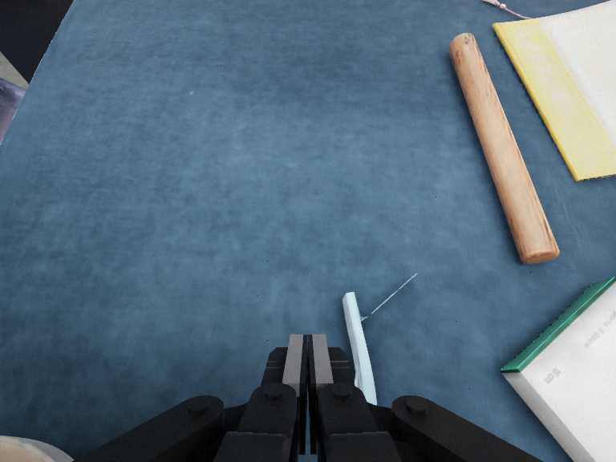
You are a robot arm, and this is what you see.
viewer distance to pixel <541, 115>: 33.8 centimeters
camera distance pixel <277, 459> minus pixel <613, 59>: -29.7 centimeters
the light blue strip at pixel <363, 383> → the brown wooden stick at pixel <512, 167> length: 21.2 centimeters
